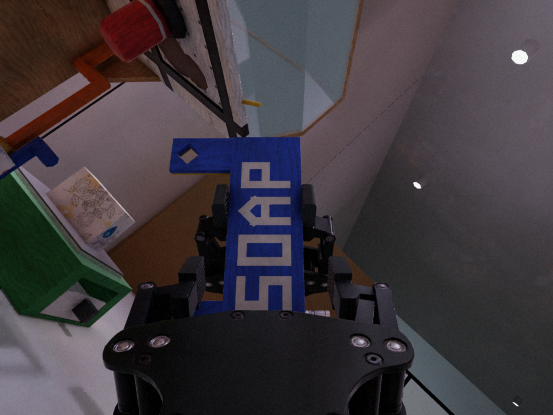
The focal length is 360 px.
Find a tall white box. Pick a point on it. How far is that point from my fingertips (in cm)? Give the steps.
Where the fingertips would meet: at (266, 275), depth: about 17.4 cm
Tall white box: at (76, 206), depth: about 46.8 cm
Ahead = object depth - fingertip depth = 46.8 - 17.4 = 29.4 cm
Right of the fingertips: about -25.4 cm
Down from the fingertips: about -3.5 cm
Straight-line distance = sqrt(ahead^2 + right^2 + down^2) = sqrt(29.4^2 + (-25.4)^2 + (-3.5)^2) = 39.0 cm
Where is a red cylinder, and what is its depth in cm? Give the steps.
Pixel: (125, 42)
Edge pixels: (106, 42), (179, 10)
Span in pixels = sqrt((179 - 106)^2 + (42 - 10)^2) = 80 px
Real span: about 6.3 cm
Depth = focal length * real span / span in pixels = 360 * 6.3 / 80 = 28.4 cm
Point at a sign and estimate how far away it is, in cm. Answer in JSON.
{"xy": [251, 281], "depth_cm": 19.7}
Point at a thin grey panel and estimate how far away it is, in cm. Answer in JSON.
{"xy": [35, 188], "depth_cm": 45.0}
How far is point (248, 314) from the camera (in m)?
0.121
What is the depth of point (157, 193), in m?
1.004
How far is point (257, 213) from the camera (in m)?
0.213
